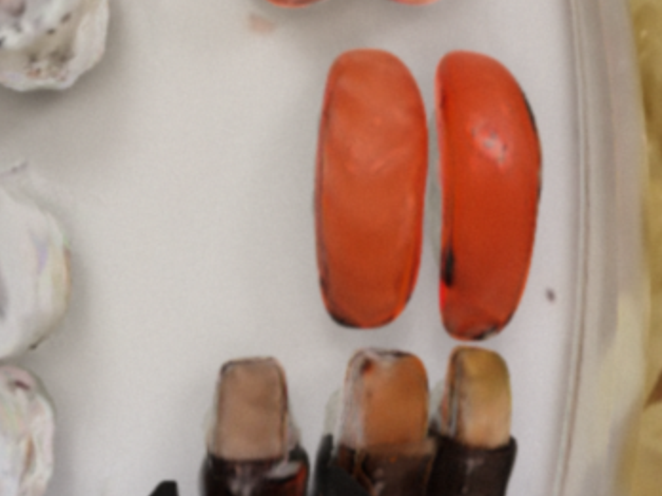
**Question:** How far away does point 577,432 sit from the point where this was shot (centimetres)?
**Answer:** The depth is 16.6 centimeters.

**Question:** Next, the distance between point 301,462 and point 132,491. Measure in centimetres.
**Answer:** My estimate is 4.9 centimeters.

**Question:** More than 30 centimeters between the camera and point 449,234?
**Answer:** No

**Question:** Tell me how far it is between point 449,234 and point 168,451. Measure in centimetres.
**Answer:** 8.6 centimeters or so.

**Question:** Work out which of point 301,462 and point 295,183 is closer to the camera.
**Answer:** Point 301,462 is closer to the camera.

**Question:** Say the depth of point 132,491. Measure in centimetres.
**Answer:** Roughly 13.8 centimeters.

